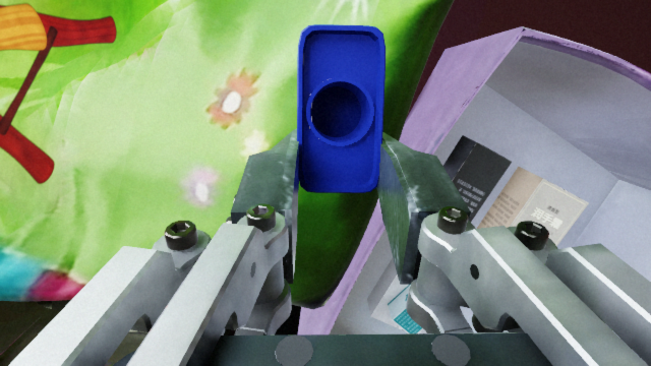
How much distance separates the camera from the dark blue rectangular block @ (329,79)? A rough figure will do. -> 11 centimeters
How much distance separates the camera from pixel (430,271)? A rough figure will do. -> 7 centimeters
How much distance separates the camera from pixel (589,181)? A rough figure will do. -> 38 centimeters
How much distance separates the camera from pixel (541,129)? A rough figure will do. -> 36 centimeters
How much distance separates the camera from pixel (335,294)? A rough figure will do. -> 28 centimeters
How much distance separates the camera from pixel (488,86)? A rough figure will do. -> 35 centimeters
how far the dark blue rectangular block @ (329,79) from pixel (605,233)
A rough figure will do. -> 38 centimeters
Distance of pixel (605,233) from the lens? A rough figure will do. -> 37 centimeters
